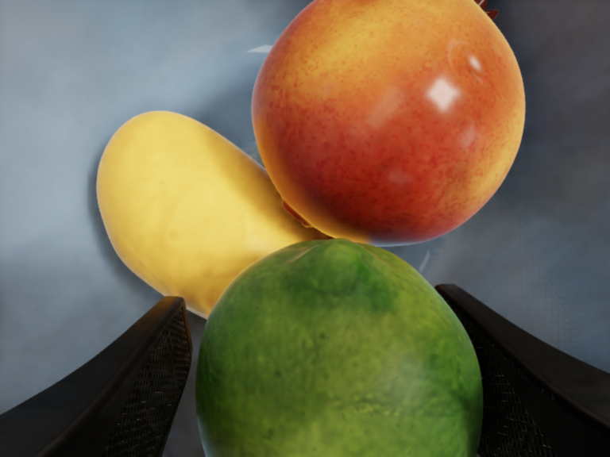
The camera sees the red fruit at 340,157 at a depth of 0.093 m.
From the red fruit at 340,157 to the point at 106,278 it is 0.110 m.
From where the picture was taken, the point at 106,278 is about 0.153 m away.
